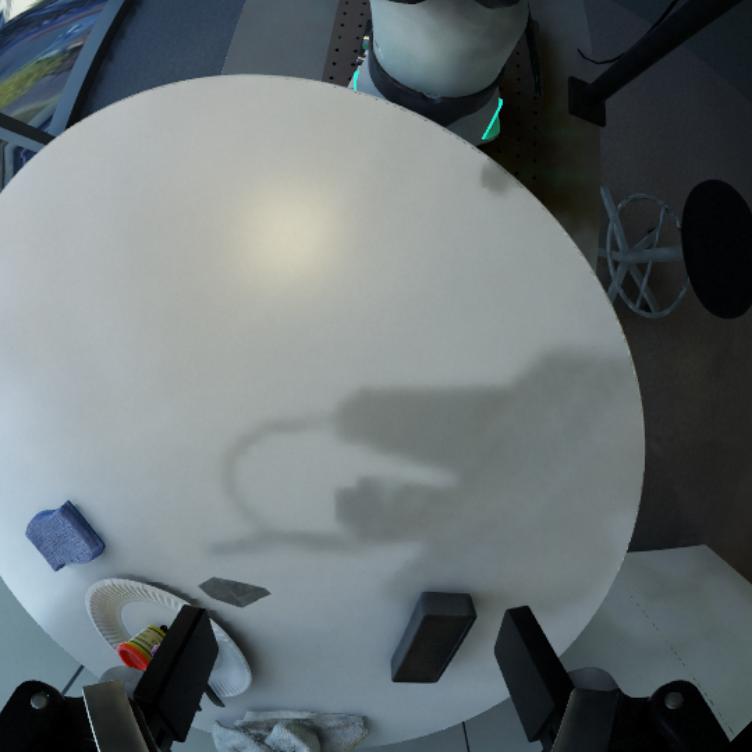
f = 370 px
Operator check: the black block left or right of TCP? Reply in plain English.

My answer: right.

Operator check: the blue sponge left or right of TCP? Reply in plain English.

My answer: left.

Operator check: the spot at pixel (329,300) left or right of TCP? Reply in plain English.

My answer: left.

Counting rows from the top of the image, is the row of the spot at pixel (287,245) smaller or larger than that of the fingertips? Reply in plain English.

The row number is smaller for the spot at pixel (287,245).

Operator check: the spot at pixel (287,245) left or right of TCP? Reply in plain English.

My answer: left.

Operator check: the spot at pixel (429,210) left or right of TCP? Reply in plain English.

My answer: right.

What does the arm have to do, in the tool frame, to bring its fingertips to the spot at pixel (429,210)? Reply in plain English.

The gripper should go 51 mm to the right, 164 mm up and 162 mm forward.

